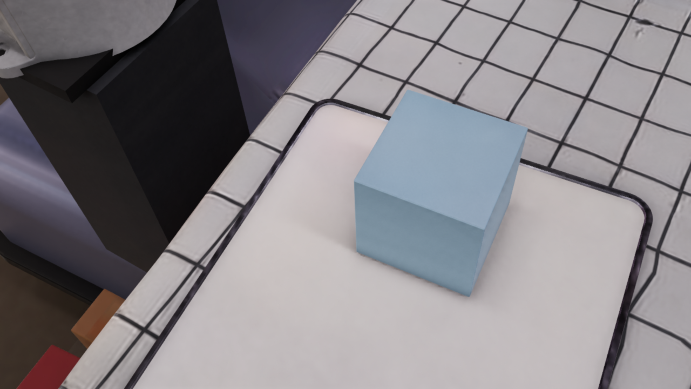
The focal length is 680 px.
### Say the depth of the point at (x=329, y=329). In centimetres, please. No need to be exact.
Around 37 cm

### Can you measure the point at (x=283, y=283) to the blue cube at pixel (x=433, y=145) (centimetres)? No need to be exact.
Around 12 cm

### How far off is the blue cube at pixel (x=433, y=145) from whoever took this picture (centimetres)? No need to be exact.
Around 35 cm

### Which has the lower depth value, the point at (x=173, y=278) or the point at (x=115, y=142)?
The point at (x=173, y=278)

### What's the depth of the point at (x=283, y=283) in this frame (centimetres)? No need to be exact.
Around 39 cm

